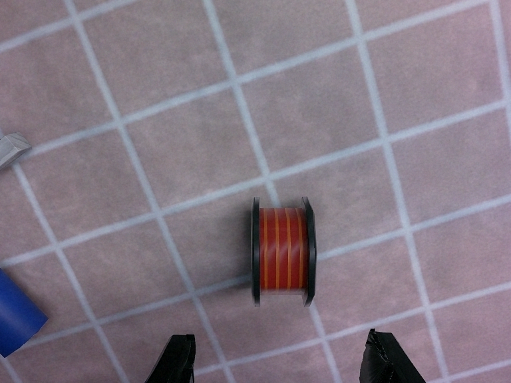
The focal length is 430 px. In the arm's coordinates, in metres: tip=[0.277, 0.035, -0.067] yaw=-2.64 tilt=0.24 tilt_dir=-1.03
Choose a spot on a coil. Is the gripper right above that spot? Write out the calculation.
Coil: pixel (287, 233)
Where the gripper would land: (276, 293)
Gap right in the image ≈ 0.002 m
Gap up in the image ≈ 0.025 m
Image right, in the arm's axes = (cos(yaw), sin(yaw)) = (cos(-2.64), sin(-2.64)) = (-0.877, -0.481)
Image up, in the arm's axes = (-sin(yaw), cos(yaw)) = (0.481, -0.877)
Move = gap right × image right + gap up × image up = 0.002 × (-0.877, -0.481) + 0.025 × (0.481, -0.877) = (0.010, -0.023) m
Target = tip + move = (0.277, 0.035) + (0.010, -0.023) = (0.287, 0.012) m
Distance to move = √(0.010² + (-0.023)²) = 0.025 m
Lined up (within 0.02 m)? 0.025 ≥ 0.02, so no
